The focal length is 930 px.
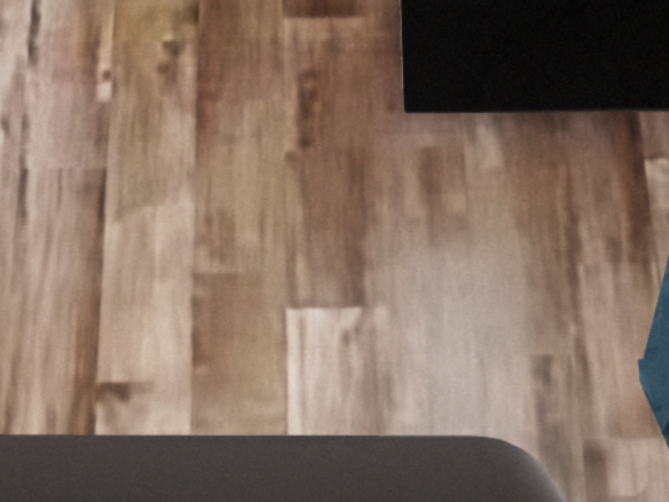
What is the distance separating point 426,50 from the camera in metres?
1.060

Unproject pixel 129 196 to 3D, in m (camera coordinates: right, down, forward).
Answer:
(-0.226, -0.060, 1.024)

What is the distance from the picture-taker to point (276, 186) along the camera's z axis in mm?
1027

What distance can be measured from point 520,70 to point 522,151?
0.093 meters

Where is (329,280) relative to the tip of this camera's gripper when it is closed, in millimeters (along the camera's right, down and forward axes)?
(1, 24, 883)

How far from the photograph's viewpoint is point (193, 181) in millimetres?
1029

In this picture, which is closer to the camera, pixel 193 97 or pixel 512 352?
pixel 512 352

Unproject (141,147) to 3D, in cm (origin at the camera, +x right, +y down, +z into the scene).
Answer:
(-21.7, -11.6, 104.0)

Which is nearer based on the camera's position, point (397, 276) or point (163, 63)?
point (397, 276)

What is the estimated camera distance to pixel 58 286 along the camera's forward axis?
0.995 m

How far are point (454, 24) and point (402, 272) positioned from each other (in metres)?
0.298

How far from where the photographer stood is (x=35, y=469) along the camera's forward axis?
0.027 m

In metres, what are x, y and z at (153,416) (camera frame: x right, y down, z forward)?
(-0.186, 0.170, 0.956)

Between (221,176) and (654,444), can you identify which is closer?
(654,444)

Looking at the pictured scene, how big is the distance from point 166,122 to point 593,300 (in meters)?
0.507

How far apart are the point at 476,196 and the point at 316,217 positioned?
17.6 cm

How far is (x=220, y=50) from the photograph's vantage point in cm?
107.4

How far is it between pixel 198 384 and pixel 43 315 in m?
0.184

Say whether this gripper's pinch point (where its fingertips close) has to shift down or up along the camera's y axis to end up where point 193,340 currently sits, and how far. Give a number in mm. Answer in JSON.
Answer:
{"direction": "down", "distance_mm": 87}

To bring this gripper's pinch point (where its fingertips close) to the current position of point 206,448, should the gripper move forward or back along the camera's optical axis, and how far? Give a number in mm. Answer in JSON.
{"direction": "back", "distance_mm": 84}

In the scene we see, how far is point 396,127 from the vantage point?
1.046 meters

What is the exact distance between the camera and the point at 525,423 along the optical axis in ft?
3.127

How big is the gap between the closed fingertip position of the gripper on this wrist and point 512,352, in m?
0.887

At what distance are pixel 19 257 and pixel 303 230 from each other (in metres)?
0.309

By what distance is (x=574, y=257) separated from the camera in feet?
3.289
